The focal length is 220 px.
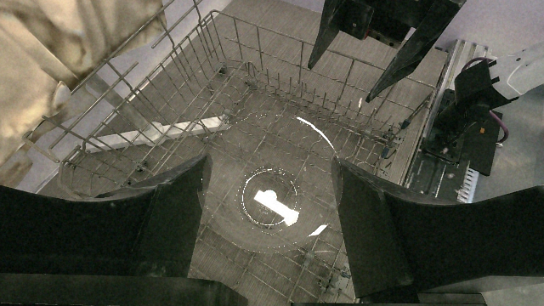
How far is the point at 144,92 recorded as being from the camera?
2.089ft

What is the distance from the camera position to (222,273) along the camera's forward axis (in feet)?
1.422

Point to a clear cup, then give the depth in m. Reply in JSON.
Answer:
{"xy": [263, 188], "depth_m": 0.208}

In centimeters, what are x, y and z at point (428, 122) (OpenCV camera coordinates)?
(38.3, -7.4, 54.8)

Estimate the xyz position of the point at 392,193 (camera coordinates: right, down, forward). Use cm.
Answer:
(4.5, 1.5, 8.3)

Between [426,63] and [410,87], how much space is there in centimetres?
10.3

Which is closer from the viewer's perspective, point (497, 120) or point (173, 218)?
point (173, 218)

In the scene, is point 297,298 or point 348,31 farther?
point 297,298

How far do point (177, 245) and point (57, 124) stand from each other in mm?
360

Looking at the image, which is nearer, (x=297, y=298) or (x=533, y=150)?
(x=297, y=298)

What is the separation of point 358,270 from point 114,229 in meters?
0.102

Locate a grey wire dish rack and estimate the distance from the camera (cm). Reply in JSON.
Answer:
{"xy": [398, 137], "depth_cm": 44.4}

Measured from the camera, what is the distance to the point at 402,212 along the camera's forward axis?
75mm

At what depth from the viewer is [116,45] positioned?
0.361 m

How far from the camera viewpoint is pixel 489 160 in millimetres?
495

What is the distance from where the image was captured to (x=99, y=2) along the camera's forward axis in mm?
306

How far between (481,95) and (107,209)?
22.06 inches

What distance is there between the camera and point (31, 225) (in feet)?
0.137

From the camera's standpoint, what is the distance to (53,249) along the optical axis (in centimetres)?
4.6
